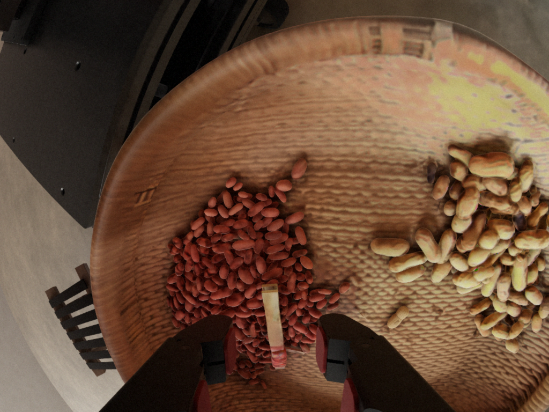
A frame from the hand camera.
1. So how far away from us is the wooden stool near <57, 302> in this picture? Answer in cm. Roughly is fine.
51 cm
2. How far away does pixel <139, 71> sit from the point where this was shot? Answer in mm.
203 mm
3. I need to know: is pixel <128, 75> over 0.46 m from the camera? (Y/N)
N
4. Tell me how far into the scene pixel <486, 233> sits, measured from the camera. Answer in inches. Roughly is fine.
7 in
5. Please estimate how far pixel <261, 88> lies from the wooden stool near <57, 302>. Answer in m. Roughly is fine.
0.77 m
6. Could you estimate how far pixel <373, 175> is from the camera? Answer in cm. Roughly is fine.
22 cm
